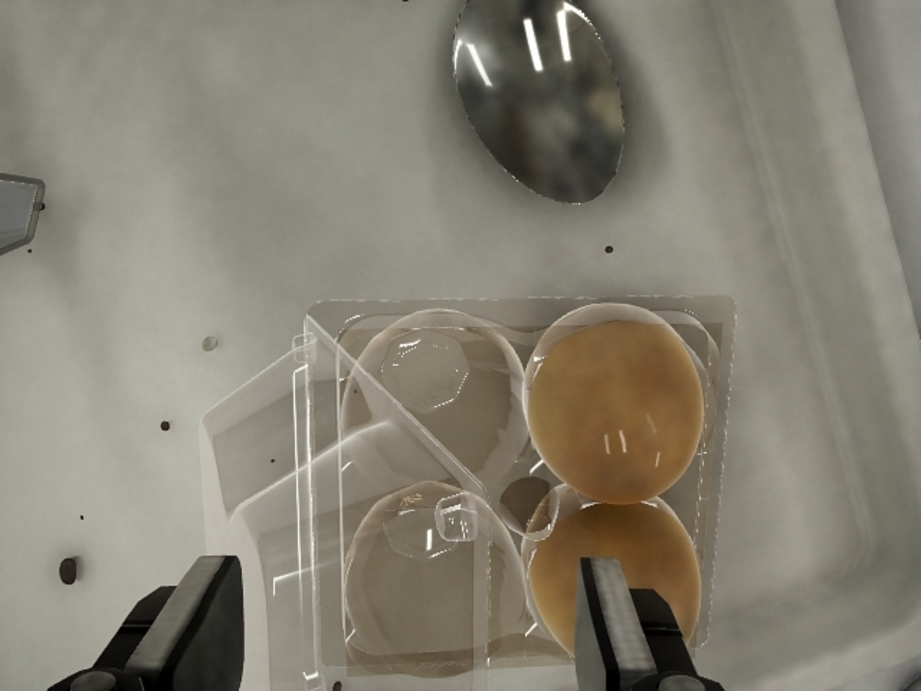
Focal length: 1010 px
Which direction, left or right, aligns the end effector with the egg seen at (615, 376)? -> Right.
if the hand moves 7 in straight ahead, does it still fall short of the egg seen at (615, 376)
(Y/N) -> N.
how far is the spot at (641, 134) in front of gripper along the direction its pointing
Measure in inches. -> 5.1 in.
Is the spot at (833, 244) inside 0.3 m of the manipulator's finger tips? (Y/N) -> Y.
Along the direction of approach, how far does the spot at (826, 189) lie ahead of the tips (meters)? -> 0.113 m.
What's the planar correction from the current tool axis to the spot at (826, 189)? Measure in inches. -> Right 4.2 in, then up 2.4 in.
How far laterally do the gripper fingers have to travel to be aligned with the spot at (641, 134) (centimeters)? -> Right 5.9 cm.
